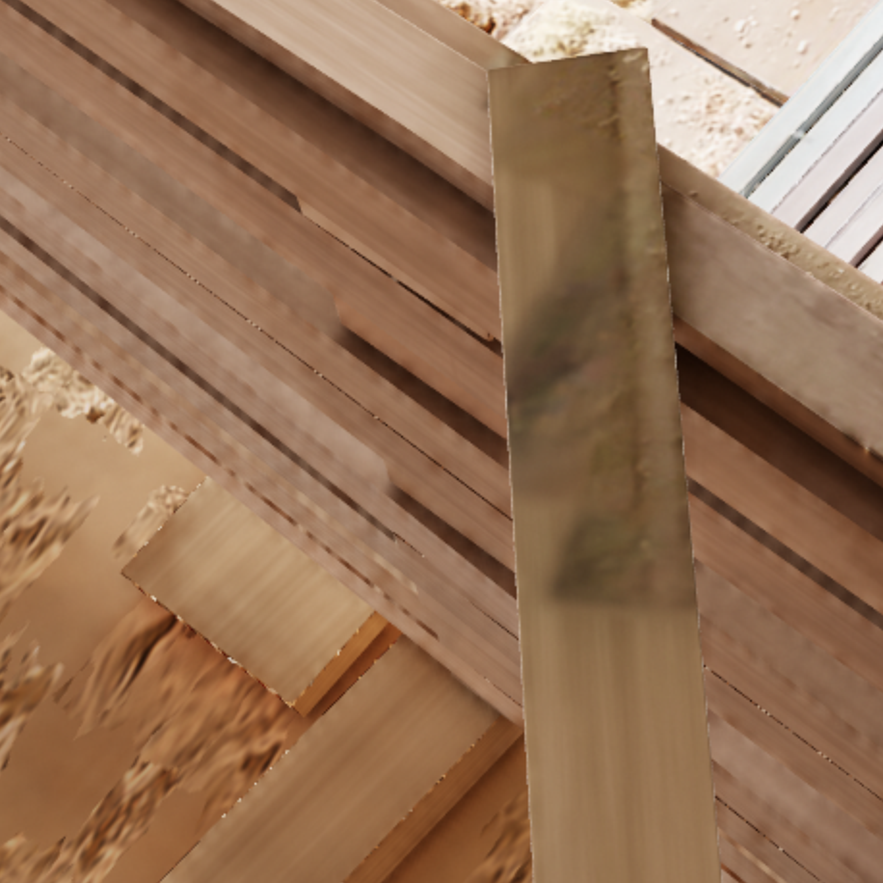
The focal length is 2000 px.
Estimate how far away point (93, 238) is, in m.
1.026
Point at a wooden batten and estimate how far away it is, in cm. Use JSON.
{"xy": [635, 750], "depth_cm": 53.6}
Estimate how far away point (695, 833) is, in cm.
52.5
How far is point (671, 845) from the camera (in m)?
0.526
